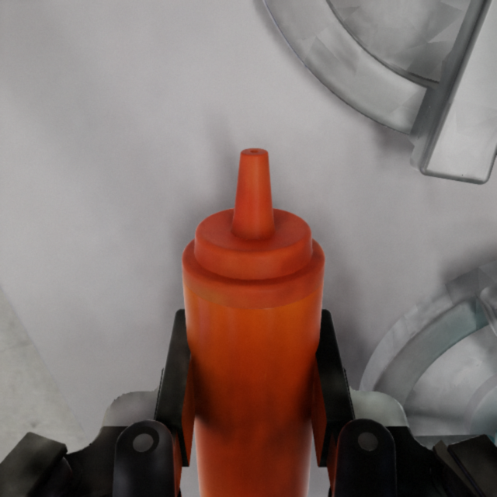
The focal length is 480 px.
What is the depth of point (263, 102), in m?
0.14
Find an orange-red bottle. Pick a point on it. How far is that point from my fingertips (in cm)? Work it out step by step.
Where the fingertips would meet: pixel (253, 331), depth ~ 14.5 cm
Orange-red bottle: pixel (276, 343), depth ~ 11.1 cm
Forward = object depth - fingertip depth = 11.1 - 14.5 = -3.4 cm
Right of the fingertips ~ 0.5 cm
Down from the fingertips ~ -0.3 cm
Straight-line distance = sqrt(forward**2 + right**2 + down**2) = sqrt((-3.4)**2 + 0.5**2 + (-0.3)**2) = 3.4 cm
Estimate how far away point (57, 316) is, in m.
0.17
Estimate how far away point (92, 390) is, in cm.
19.1
